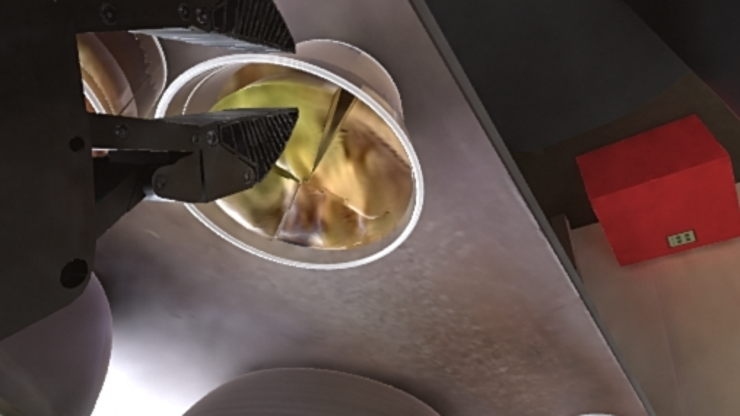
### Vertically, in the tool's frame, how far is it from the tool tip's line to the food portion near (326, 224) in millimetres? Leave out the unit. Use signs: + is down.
83

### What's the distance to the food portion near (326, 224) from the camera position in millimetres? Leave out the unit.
245

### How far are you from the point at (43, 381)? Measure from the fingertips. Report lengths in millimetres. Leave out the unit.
362

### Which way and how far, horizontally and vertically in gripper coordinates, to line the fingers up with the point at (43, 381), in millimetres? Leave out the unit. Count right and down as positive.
[-257, 242]

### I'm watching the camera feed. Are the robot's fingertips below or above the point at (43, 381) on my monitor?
above

